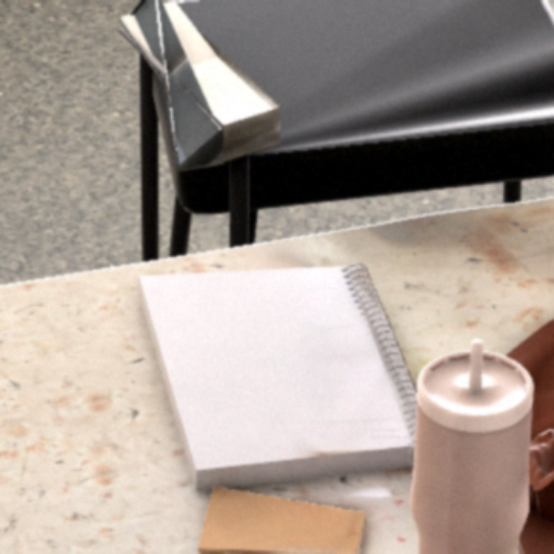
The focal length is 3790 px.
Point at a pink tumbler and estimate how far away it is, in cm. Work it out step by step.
Position in the image: (465, 507)
Endpoints: (412, 477), (529, 481)
Size in the image = √((529 − 412)² + (481 − 477)²) = 117 px
Real size ≈ 9.2 cm
Distance from the camera = focal length × real size ÷ size in the image = 3790 × 9.2 ÷ 117 = 298.0 cm
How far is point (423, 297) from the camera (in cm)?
347.3
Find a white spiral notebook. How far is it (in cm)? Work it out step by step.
Position in the image: (328, 368)
Endpoints: (165, 384), (403, 356)
Size in the image = √((403 − 165)² + (384 − 356)²) = 240 px
Real size ≈ 21.4 cm
Distance from the camera = focal length × real size ÷ size in the image = 3790 × 21.4 ÷ 240 = 337.9 cm
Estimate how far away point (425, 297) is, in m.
3.47
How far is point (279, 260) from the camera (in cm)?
352.0
